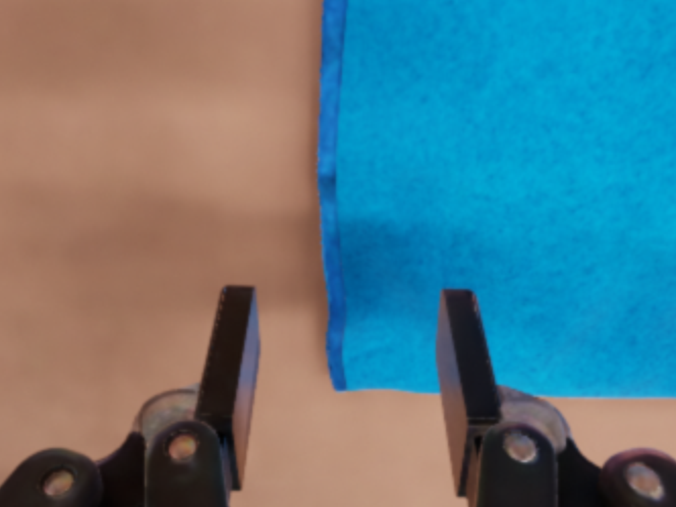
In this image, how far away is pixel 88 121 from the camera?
0.560ft

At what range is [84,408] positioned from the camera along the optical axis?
0.239m

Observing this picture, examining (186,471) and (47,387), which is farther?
(47,387)

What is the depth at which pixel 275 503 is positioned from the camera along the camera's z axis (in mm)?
272

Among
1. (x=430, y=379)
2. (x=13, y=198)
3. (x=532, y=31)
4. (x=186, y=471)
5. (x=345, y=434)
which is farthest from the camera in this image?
(x=345, y=434)

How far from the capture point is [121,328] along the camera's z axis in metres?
0.215

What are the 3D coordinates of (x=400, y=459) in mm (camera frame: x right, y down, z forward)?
(23, 77, 254)

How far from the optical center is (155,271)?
7.91 inches

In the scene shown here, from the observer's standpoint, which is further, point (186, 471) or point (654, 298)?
point (654, 298)

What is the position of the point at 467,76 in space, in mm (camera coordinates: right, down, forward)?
(31, -43, 159)

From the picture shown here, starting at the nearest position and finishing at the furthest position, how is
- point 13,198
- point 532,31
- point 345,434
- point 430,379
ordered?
1. point 532,31
2. point 13,198
3. point 430,379
4. point 345,434

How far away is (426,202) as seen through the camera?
0.181 m

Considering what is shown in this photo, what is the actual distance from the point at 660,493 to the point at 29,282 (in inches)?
6.97

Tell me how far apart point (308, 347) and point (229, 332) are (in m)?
0.089

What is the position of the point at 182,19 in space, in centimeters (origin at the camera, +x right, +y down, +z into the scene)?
(-3.7, -5.5, 15.4)

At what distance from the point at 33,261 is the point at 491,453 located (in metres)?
0.149

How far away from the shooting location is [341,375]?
8.35 inches

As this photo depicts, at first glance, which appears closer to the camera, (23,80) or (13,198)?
(23,80)

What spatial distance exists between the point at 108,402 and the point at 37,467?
5.36 inches

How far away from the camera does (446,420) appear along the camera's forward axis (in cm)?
14.1

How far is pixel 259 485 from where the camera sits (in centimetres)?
26.5

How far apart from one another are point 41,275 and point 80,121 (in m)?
0.057

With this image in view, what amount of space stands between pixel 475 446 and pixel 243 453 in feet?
0.147
